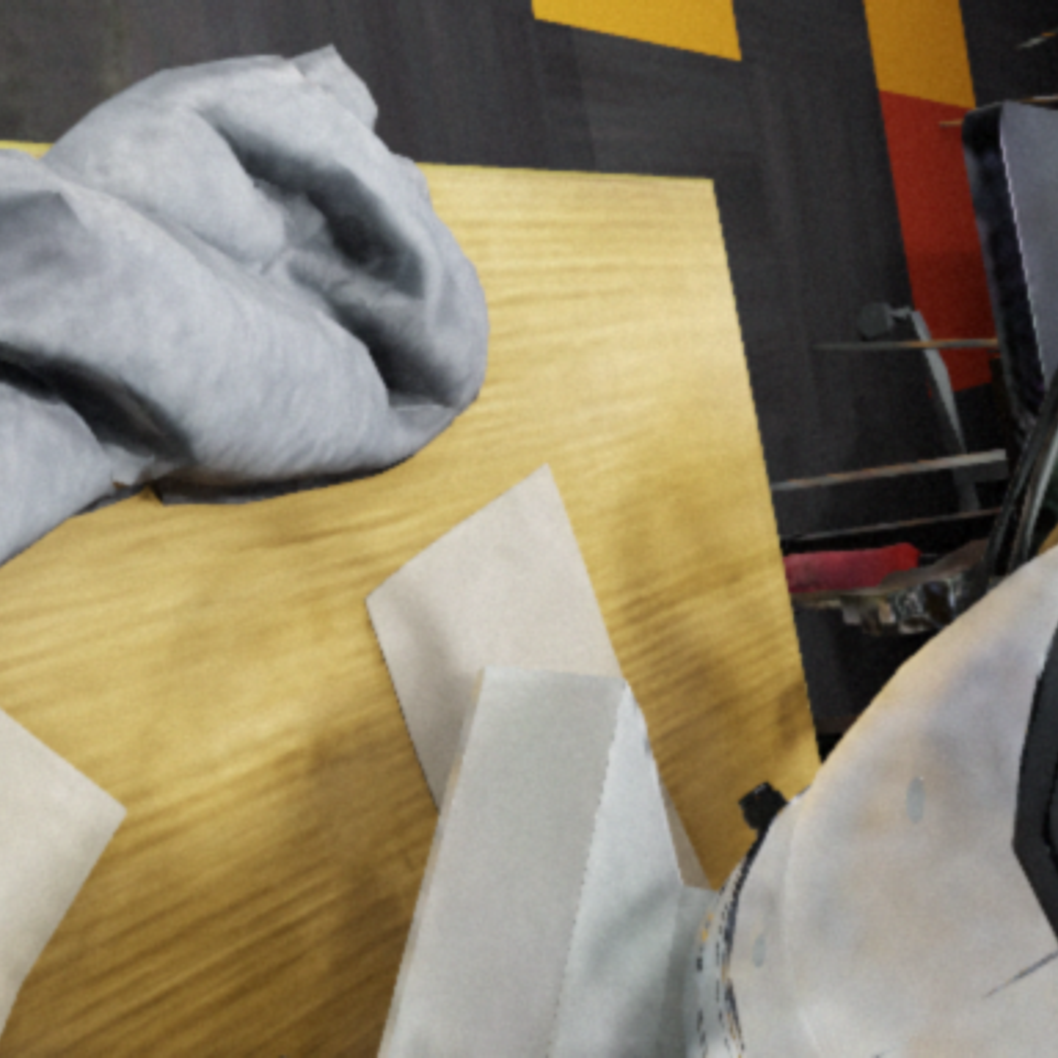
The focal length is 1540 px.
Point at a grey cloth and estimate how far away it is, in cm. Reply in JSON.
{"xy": [31, 392], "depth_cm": 30.9}
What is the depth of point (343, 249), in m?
0.390
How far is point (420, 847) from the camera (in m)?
0.416
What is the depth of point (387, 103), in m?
1.718
